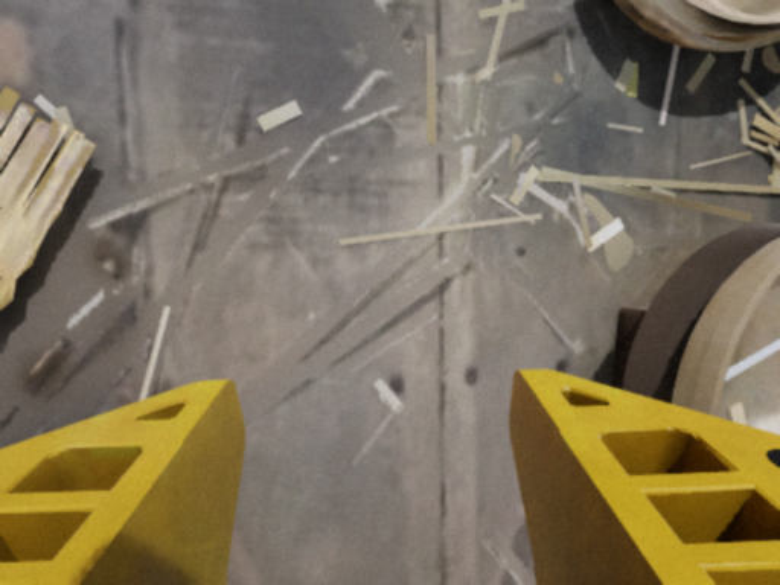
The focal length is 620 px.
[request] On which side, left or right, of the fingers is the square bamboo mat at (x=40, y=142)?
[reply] Left.
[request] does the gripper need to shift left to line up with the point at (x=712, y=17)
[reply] No.
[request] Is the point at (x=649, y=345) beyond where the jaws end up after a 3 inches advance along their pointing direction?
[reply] Yes.
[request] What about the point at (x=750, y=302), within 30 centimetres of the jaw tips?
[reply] Yes.
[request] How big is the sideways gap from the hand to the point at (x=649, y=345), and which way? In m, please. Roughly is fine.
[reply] 0.11 metres to the right.
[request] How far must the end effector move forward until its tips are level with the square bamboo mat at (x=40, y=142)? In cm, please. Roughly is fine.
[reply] Around 15 centimetres.
